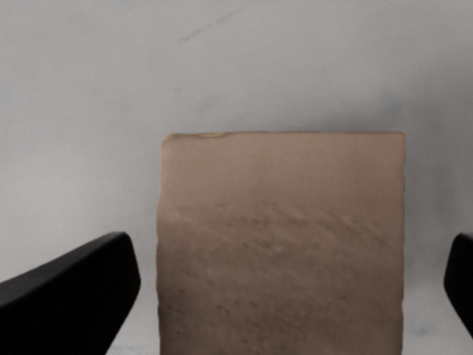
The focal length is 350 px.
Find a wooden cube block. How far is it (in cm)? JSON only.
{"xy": [264, 214], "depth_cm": 8.3}
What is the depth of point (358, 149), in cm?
8.2
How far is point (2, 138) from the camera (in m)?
0.146
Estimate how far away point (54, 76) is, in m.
0.145
